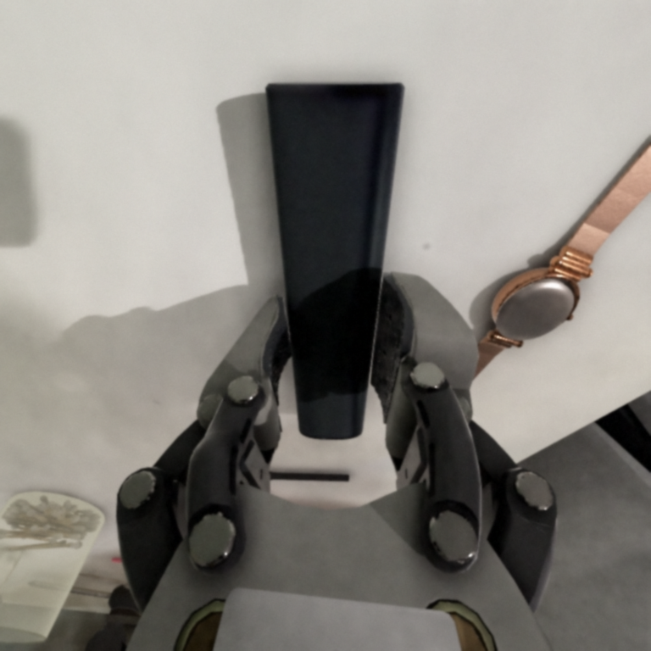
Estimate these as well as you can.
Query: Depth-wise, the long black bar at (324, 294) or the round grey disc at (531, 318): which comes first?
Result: The long black bar, it seems.
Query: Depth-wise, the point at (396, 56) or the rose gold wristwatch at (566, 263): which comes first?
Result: The point at (396, 56), it seems.
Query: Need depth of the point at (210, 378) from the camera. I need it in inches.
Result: It's about 4 inches away.
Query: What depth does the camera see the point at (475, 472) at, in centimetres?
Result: I'd estimate 6 centimetres.
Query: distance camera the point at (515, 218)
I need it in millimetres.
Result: Estimated at 117 millimetres.
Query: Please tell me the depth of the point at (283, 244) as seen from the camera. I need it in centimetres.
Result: It's roughly 10 centimetres from the lens.
